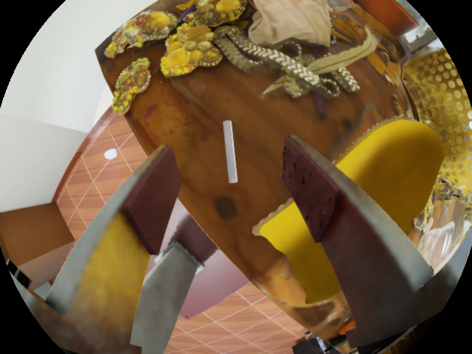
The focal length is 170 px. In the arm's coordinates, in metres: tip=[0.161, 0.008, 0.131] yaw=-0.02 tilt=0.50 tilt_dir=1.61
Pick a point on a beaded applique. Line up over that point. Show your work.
Beaded applique: pixel (136, 78)
Where the gripper would land: (232, 165)
Gap right in the image ≈ -0.098 m
Gap up in the image ≈ 0.105 m
Image right, in the arm's axes = (cos(yaw), sin(yaw)) = (cos(-0.02), sin(-0.02)) = (1.000, -0.020)
Image up, in the arm's axes = (-sin(yaw), cos(yaw)) = (0.020, 1.000)
Move = gap right * image right + gap up * image up = -0.098 * (1.000, -0.020) + 0.105 * (0.020, 1.000) = (-0.096, 0.107) m
Target = tip + move = (0.161, 0.008) + (-0.096, 0.107) = (0.065, 0.115) m
Distance to move = sqrt((-0.096)^2 + 0.107^2) = 0.144 m
Lined up before moving (within 0.02 m)? 0.144 >= 0.02, so no
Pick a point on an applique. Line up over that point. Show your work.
Applique: pixel (193, 53)
Where the gripper would land: (232, 165)
Gap right in the image ≈ -0.031 m
Gap up in the image ≈ 0.115 m
Image right, in the arm's axes = (cos(yaw), sin(yaw)) = (cos(-0.02), sin(-0.02)) = (1.000, -0.020)
Image up, in the arm's axes = (-sin(yaw), cos(yaw)) = (0.020, 1.000)
Move = gap right * image right + gap up * image up = -0.031 * (1.000, -0.020) + 0.115 * (0.020, 1.000) = (-0.029, 0.116) m
Target = tip + move = (0.161, 0.008) + (-0.029, 0.116) = (0.132, 0.124) m
Distance to move = sqrt((-0.029)^2 + 0.116^2) = 0.120 m
Lined up before moving (within 0.02 m)? 0.120 >= 0.02, so no
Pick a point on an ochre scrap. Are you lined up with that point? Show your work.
Ochre scrap: pixel (348, 30)
Where the gripper would land: (232, 165)
Gap right in the image ≈ 0.177 m
Gap up in the image ≈ 0.190 m
Image right, in the arm's axes = (cos(yaw), sin(yaw)) = (cos(-0.02), sin(-0.02)) = (1.000, -0.020)
Image up, in the arm's axes = (-sin(yaw), cos(yaw)) = (0.020, 1.000)
Move = gap right * image right + gap up * image up = 0.177 * (1.000, -0.020) + 0.190 * (0.020, 1.000) = (0.181, 0.186) m
Target = tip + move = (0.161, 0.008) + (0.181, 0.186) = (0.342, 0.194) m
Distance to move = sqrt(0.181^2 + 0.186^2) = 0.260 m
Lined up (within 0.02 m)? 0.260 >= 0.02, so no
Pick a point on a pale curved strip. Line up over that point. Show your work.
Pale curved strip: pixel (353, 56)
Where the gripper would land: (232, 165)
Gap right in the image ≈ 0.141 m
Gap up in the image ≈ 0.116 m
Image right, in the arm's axes = (cos(yaw), sin(yaw)) = (cos(-0.02), sin(-0.02)) = (1.000, -0.020)
Image up, in the arm's axes = (-sin(yaw), cos(yaw)) = (0.020, 1.000)
Move = gap right * image right + gap up * image up = 0.141 * (1.000, -0.020) + 0.116 * (0.020, 1.000) = (0.143, 0.113) m
Target = tip + move = (0.161, 0.008) + (0.143, 0.113) = (0.304, 0.121) m
Distance to move = sqrt(0.143^2 + 0.113^2) = 0.182 m
Lined up before moving (within 0.02 m)? 0.182 >= 0.02, so no
